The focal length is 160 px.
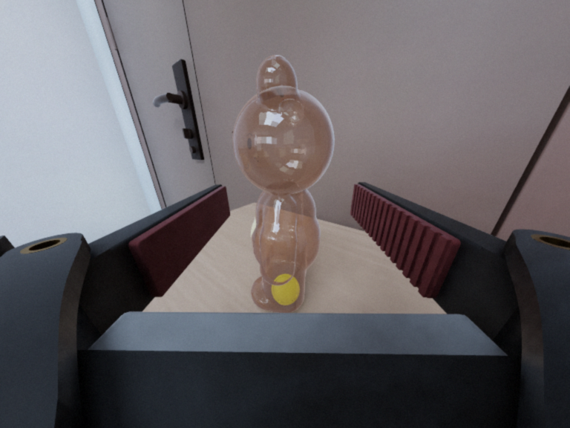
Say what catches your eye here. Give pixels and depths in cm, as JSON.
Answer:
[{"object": "brown bear coin bank", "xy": [283, 116], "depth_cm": 8.4}]

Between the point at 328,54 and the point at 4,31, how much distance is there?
5.390ft

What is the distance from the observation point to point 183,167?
2.309 ft

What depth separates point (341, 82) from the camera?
0.834 feet

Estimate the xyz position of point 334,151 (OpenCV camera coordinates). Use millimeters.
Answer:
(88, -111, 292)

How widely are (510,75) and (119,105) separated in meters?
1.611

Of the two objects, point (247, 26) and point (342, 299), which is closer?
point (342, 299)

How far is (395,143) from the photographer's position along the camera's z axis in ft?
0.773

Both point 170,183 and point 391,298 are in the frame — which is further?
point 170,183

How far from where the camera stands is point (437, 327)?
2.2 cm

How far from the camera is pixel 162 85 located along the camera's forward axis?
598 mm

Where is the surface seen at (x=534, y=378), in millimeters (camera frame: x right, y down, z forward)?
(22, 15, 15)

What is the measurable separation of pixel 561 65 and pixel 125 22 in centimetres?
114.3

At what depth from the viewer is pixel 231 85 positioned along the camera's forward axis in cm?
39.3

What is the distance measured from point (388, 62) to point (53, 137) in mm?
1682

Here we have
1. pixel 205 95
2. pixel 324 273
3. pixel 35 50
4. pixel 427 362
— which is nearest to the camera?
pixel 427 362

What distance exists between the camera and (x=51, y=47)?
0.894m

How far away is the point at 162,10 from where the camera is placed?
46.8 cm
